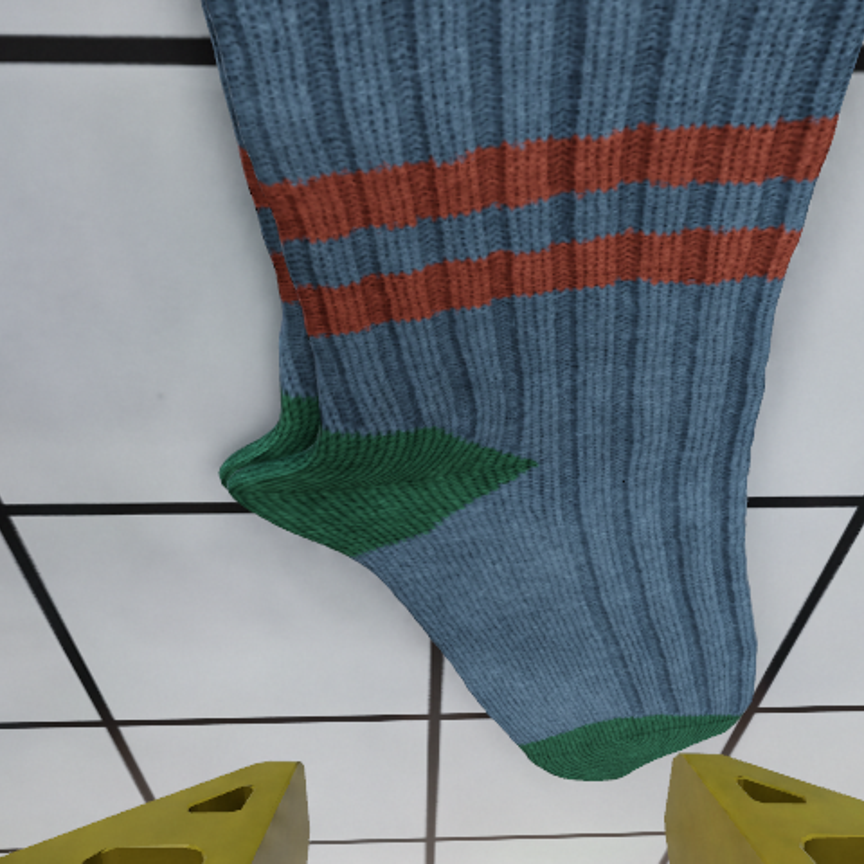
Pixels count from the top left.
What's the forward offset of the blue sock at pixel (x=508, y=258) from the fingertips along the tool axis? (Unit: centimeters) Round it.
6 cm forward.
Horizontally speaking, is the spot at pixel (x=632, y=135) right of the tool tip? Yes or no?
Yes.
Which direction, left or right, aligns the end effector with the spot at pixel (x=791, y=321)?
Pretty sure it's right.
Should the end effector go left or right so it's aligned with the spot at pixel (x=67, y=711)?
Easy: left.
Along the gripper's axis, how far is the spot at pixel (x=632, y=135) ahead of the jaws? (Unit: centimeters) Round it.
5 cm ahead.
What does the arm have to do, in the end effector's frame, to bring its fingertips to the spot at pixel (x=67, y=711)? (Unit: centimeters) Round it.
Shift 12 cm left, 10 cm down and 12 cm forward.
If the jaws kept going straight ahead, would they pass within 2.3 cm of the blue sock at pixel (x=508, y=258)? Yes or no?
No.
